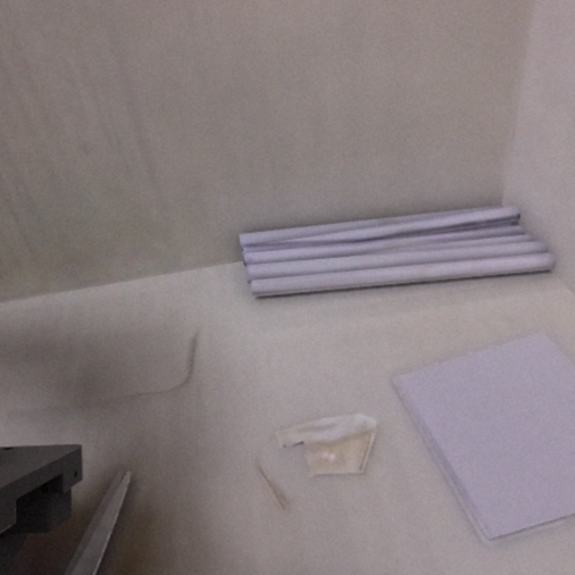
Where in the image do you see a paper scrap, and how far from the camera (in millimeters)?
[341,424], 277 millimeters

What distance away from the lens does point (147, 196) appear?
1.192 ft

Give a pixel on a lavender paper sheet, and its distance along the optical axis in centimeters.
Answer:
(565, 432), 25.7 centimeters

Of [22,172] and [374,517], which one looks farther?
[22,172]

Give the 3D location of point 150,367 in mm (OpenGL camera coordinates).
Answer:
(-86, -50, -330)

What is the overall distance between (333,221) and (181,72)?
0.151m

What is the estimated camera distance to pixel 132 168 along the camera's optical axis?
350 mm

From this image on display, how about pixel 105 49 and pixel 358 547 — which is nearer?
pixel 358 547

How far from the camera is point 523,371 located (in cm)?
29.0

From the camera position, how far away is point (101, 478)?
27.2 cm

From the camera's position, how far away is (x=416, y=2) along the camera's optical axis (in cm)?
30.9

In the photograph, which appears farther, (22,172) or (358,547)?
(22,172)

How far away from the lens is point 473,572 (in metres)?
0.215

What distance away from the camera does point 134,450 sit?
0.929ft

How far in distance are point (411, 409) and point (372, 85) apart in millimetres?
206

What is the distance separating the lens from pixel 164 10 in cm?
29.5

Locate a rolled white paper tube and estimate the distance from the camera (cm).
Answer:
(341, 276), 35.9 cm

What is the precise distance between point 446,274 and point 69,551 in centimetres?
26.9

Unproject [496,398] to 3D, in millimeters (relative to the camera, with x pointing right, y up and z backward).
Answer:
(113, -60, -278)

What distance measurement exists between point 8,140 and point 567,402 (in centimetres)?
36.0
